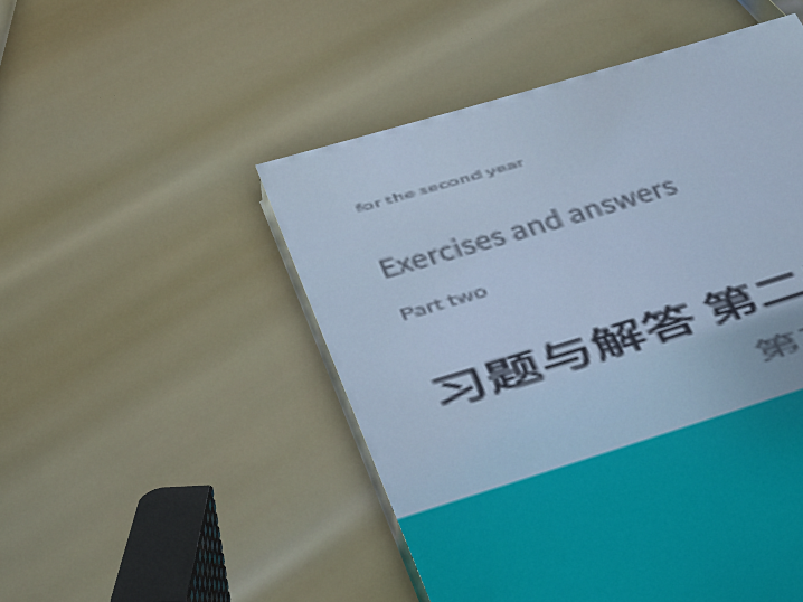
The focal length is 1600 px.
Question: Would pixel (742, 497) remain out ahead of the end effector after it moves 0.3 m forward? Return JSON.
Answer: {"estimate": false}

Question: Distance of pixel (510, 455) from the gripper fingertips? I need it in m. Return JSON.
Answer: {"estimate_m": 0.270}

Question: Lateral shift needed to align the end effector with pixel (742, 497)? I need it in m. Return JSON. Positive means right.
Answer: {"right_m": 0.070}

